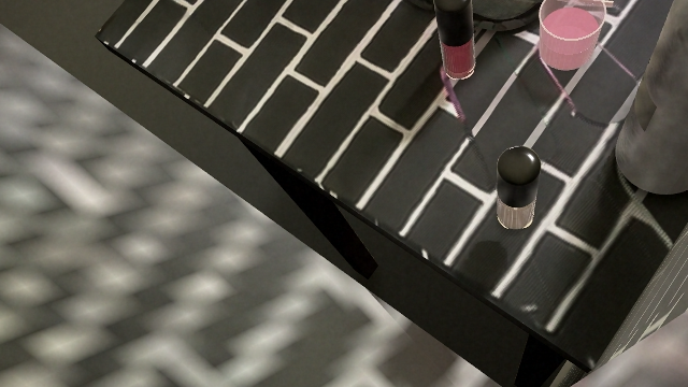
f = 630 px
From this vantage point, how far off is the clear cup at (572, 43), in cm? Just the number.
44.1

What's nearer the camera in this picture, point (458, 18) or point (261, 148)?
point (458, 18)

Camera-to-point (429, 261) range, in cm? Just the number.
45.4

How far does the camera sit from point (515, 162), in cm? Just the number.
36.5

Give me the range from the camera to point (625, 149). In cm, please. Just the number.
41.5

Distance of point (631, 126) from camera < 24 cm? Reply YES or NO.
NO.

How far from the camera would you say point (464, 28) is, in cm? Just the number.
43.5

